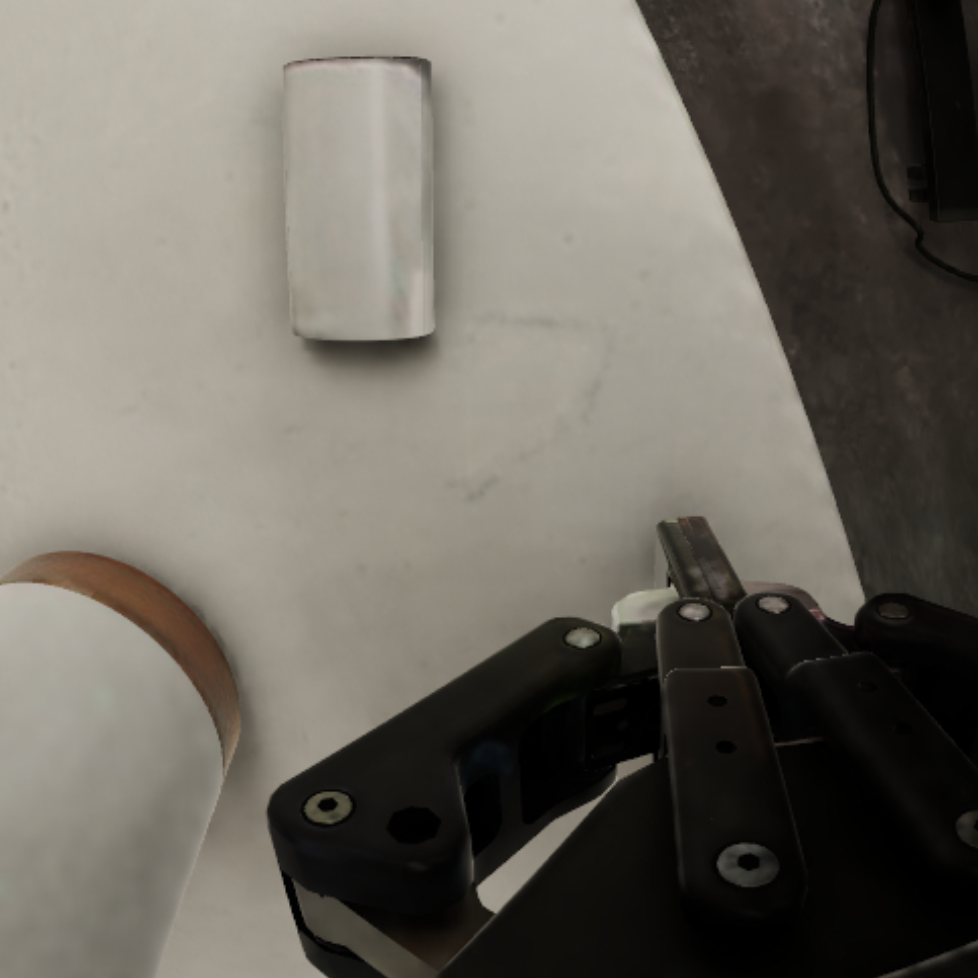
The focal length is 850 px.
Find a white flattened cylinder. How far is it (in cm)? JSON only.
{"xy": [355, 169], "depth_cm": 14.1}
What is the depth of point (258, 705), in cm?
19.6
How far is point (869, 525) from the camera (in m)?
1.127
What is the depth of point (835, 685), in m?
0.097
